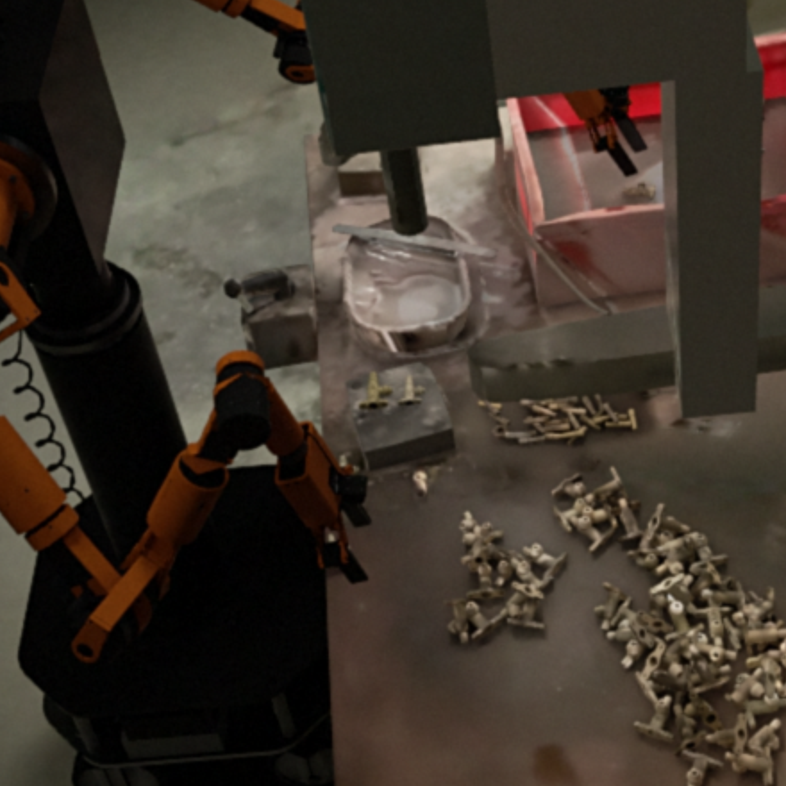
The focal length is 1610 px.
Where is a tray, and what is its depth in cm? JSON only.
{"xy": [417, 306], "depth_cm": 234.6}
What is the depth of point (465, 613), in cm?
195.9
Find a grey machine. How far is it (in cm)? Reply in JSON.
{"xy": [415, 29], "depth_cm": 174.1}
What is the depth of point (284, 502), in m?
2.674
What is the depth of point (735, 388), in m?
2.143
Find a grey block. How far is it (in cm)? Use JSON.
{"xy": [401, 436], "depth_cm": 216.4}
